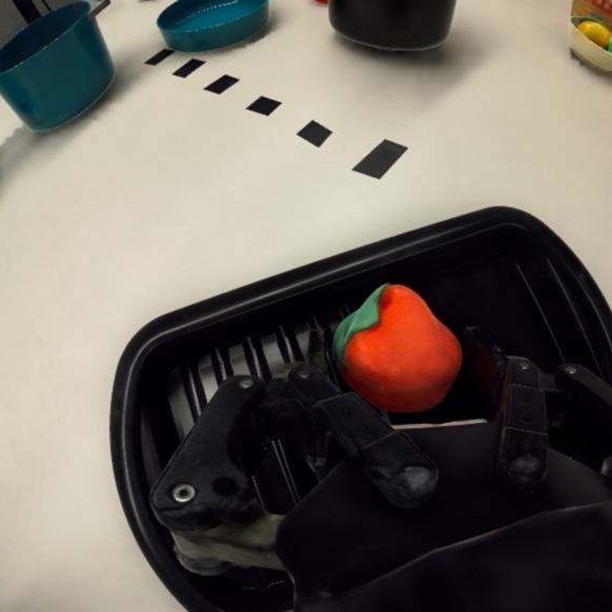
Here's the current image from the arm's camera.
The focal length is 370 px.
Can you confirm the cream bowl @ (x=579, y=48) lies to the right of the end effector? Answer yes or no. Yes
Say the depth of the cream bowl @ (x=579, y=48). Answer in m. It's about 0.260 m away.
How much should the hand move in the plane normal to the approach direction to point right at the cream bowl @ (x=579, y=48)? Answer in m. Move the gripper 0.245 m to the right and 0.245 m up.
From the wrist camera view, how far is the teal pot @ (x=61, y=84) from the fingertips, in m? 0.319 m in a straight line.
